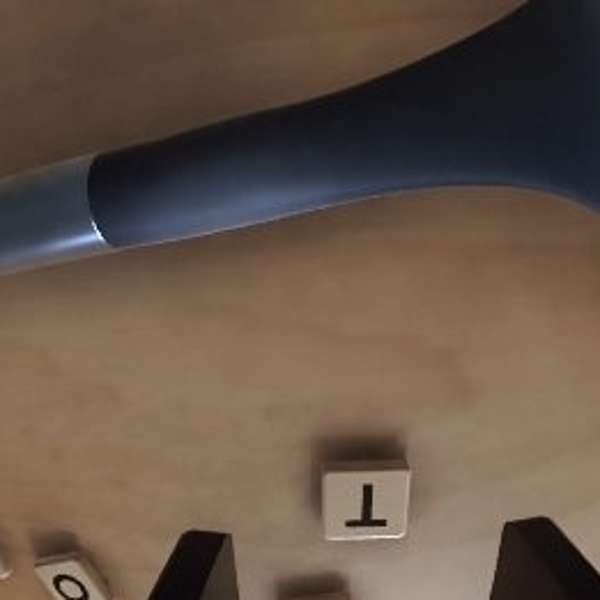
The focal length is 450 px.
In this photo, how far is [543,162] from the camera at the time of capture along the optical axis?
0.160 ft

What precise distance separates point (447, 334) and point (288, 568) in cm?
6.8

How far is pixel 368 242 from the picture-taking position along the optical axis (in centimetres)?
9.1

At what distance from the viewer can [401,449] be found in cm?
9.4

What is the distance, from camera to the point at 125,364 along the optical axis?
96mm

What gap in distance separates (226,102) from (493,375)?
0.083m

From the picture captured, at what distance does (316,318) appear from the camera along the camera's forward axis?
93 mm

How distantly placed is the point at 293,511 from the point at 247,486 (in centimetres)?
1.2

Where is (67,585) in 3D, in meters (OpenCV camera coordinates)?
(-0.065, 0.080, 0.098)

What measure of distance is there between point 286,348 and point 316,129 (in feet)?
0.157

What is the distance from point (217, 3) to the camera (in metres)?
0.088

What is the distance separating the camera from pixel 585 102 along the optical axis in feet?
0.149

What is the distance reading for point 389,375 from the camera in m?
0.093

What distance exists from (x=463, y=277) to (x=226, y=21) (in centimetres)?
7.8

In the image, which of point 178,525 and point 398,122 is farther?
point 178,525

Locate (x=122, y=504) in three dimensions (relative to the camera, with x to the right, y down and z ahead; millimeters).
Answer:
(-44, 51, 99)

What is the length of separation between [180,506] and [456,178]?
0.092 metres

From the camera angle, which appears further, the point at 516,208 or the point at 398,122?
the point at 516,208

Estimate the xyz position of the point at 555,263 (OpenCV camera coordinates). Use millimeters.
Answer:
(56, -7, 89)

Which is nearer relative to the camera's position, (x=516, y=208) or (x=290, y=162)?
(x=290, y=162)

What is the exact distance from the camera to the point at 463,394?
92 mm
